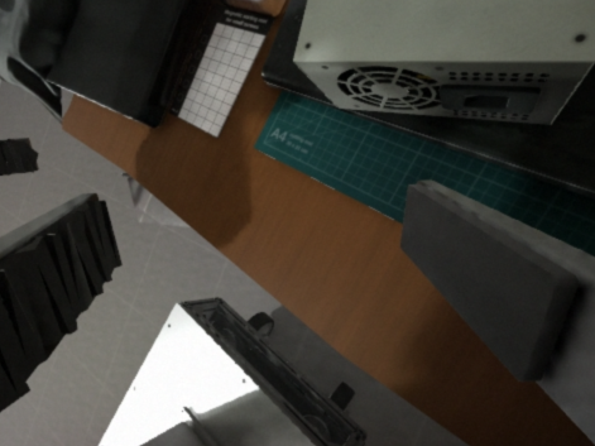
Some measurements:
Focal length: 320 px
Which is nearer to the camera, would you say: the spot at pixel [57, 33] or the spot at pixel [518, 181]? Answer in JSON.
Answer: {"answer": "spot at pixel [518, 181]"}
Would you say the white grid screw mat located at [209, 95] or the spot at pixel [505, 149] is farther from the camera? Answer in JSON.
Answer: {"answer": "white grid screw mat located at [209, 95]"}
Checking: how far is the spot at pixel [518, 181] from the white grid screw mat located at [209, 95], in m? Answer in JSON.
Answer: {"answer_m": 0.34}
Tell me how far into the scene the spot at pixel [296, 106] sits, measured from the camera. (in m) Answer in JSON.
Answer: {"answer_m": 0.34}
